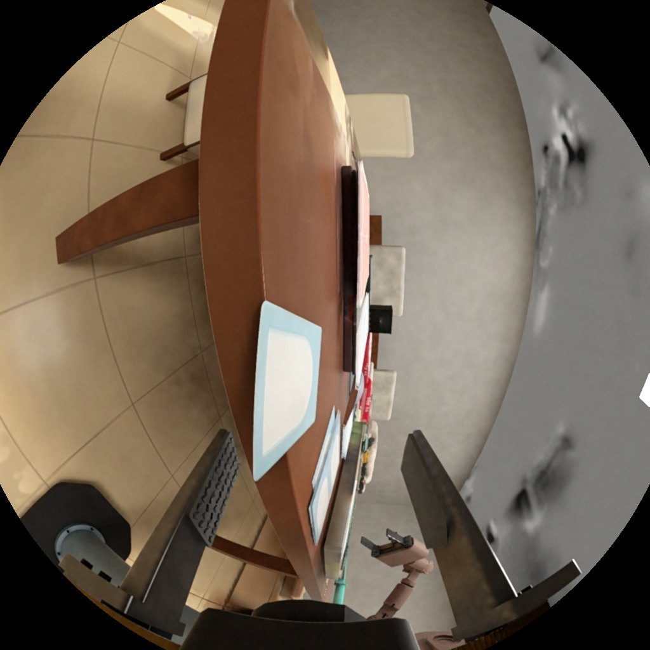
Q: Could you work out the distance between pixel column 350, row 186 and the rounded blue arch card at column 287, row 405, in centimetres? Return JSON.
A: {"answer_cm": 33.1}
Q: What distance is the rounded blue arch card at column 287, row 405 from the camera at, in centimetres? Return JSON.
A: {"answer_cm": 16.2}
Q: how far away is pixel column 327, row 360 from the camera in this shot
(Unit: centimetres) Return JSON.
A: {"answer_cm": 30.9}
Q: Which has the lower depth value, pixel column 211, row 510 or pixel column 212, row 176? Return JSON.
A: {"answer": "pixel column 211, row 510"}
